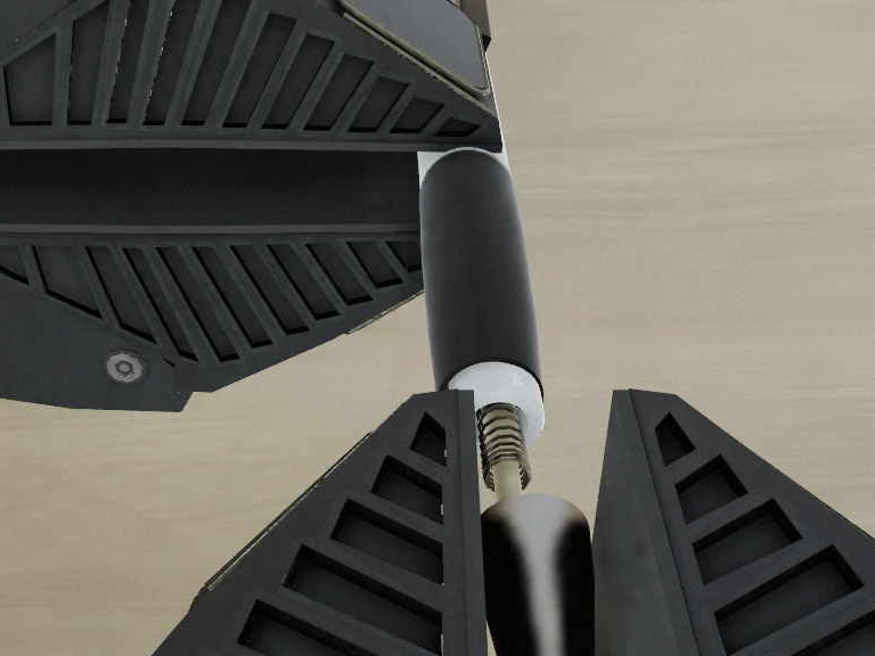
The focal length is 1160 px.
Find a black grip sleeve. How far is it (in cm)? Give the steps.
Pixel: (458, 213)
Endpoints: (423, 284), (529, 274)
Size in pixels = √((529 − 423)² + (284 − 274)²) = 106 px
True size ≈ 1.1 cm
Depth = focal length × true size / size in pixels = 1160 × 1.1 / 106 = 12.0 cm
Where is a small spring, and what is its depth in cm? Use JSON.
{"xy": [487, 459], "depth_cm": 9.7}
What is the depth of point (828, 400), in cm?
32.2
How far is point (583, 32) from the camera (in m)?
0.26
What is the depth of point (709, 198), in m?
0.28
